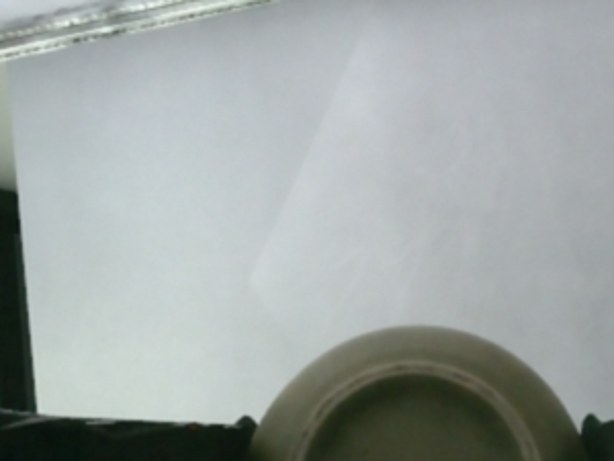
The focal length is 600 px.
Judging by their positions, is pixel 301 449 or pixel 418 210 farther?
pixel 418 210

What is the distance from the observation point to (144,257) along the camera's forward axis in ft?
2.761

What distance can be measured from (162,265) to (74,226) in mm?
141

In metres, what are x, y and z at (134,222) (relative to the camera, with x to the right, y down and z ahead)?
(-0.216, -0.007, 0.852)

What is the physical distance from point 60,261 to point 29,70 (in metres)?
0.262

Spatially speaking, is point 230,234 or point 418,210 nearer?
point 418,210

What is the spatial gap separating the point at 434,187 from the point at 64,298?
1.705 feet

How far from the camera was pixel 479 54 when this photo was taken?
689 mm

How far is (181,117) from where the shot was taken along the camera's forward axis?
0.837m

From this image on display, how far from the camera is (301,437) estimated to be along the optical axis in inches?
3.67

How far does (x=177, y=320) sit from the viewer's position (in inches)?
32.10

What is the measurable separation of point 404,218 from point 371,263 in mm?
67

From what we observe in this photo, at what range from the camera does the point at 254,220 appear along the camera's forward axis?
2.573 ft

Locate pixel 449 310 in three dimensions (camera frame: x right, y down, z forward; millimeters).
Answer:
(164, 92, 677)

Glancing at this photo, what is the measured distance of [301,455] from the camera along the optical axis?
0.302 feet

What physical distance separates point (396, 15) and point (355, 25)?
5.2cm

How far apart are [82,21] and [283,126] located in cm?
30.8

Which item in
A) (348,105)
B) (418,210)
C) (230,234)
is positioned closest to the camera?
(418,210)

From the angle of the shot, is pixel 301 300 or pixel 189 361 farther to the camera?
pixel 189 361

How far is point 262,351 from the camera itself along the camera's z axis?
0.765 metres

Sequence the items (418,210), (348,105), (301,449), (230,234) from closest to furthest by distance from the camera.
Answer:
(301,449), (418,210), (348,105), (230,234)

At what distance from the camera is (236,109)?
80.7cm

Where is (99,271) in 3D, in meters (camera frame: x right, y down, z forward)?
(-0.264, 0.057, 0.866)
